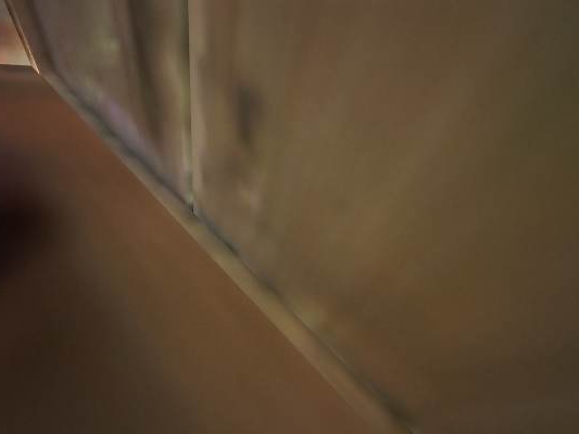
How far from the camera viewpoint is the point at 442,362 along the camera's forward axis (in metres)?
0.113

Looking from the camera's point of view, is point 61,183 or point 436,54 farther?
point 61,183

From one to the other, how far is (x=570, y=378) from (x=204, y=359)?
6.83 inches

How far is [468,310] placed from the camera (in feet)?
0.308

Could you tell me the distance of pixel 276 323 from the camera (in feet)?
0.569

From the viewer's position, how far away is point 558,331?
7.6cm

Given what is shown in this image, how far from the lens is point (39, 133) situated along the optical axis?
25.8 cm

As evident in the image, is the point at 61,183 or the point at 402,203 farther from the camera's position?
the point at 61,183

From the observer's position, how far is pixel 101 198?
21.8cm

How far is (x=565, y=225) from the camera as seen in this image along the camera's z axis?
2.55 inches

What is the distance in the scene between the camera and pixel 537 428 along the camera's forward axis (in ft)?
0.306

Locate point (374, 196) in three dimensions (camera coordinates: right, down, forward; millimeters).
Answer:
(40, -9, 103)

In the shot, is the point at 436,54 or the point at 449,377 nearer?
the point at 436,54

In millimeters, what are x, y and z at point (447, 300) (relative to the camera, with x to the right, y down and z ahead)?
(71, 37, 99)

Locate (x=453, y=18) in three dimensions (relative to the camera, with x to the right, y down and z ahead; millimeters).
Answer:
(49, -59, 65)

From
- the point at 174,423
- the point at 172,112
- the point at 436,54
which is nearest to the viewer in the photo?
the point at 436,54

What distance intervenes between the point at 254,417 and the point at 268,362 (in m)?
0.028

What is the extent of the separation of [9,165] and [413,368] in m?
0.358

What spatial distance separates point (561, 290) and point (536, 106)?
0.061 metres

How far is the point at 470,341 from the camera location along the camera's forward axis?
0.323ft

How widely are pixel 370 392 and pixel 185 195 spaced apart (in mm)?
227

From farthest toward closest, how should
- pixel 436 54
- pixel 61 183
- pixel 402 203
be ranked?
pixel 61 183, pixel 402 203, pixel 436 54

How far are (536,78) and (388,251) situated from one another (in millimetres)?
77
